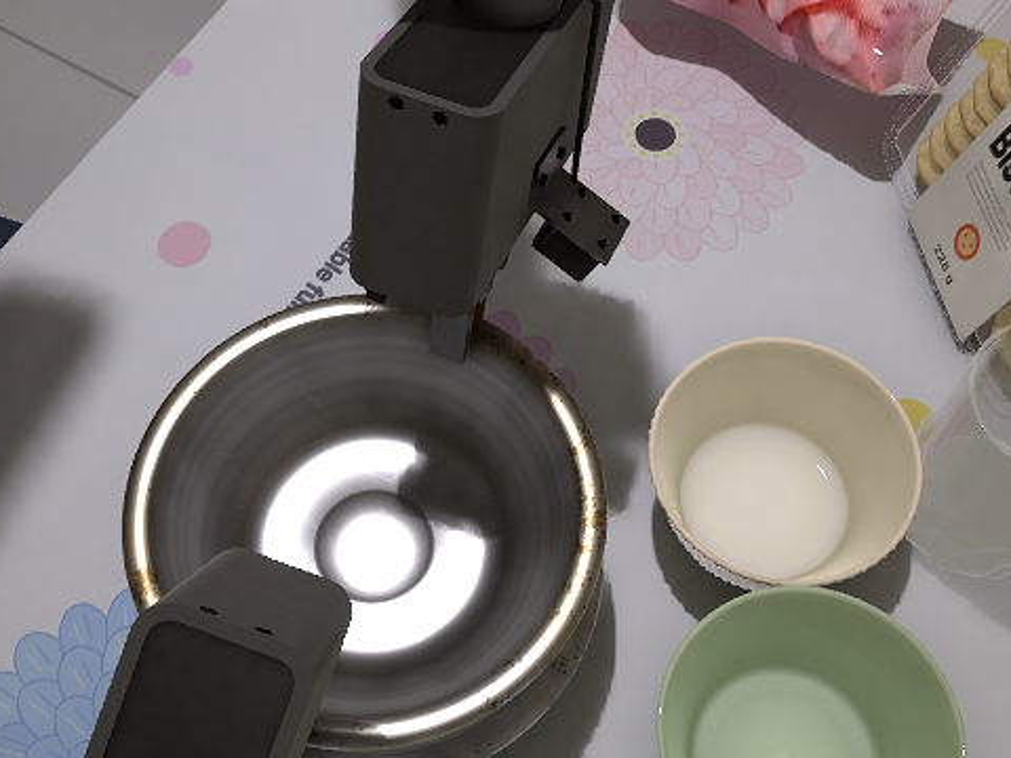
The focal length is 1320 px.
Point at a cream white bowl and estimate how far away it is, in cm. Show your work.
Pixel: (809, 468)
Endpoints: (726, 345), (844, 580)
Apparent span = √((844 − 726)² + (580 − 345)²) = 263 px
Actual span ≈ 11.5 cm
Distance from the camera = focal length × actual span / apparent span = 1320 × 11.5 / 263 = 57.7 cm
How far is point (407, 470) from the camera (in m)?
0.57
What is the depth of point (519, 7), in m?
0.42
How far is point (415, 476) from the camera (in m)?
0.57
